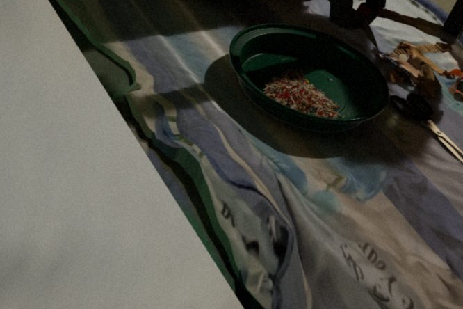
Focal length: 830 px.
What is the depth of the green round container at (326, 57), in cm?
175.9
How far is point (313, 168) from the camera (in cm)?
159.5
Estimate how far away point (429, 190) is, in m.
1.63
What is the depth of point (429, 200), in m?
1.61
